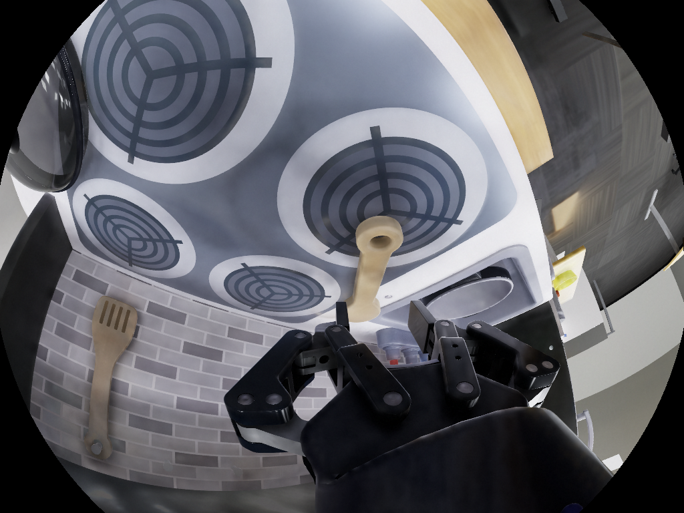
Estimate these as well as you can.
The side of the gripper that pixel (x=461, y=303) is on is the right.
The TCP reaches pixel (x=393, y=361) after a tool-frame translation of 2 inches to the right, 5 inches down and 4 inches forward.
In the wrist camera frame, the gripper points at pixel (x=376, y=281) by going up.
